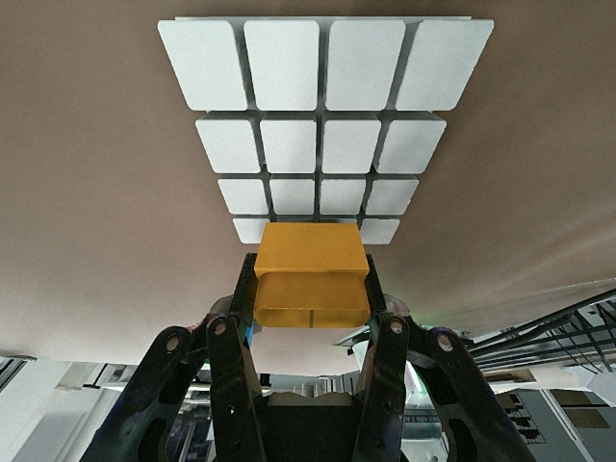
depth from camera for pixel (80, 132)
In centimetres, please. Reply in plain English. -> 11.8 cm or so.
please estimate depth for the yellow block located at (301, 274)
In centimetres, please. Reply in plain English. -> 9.9 cm from the camera.
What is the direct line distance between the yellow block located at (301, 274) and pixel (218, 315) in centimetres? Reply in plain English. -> 4.3 cm or so.
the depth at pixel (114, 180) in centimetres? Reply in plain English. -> That's 14.2 cm.
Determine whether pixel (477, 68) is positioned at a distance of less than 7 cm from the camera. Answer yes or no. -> no
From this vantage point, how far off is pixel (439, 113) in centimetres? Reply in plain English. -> Somewhere near 10.8 cm.
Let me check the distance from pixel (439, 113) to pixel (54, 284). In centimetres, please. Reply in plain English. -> Roughly 48.5 cm in a straight line.
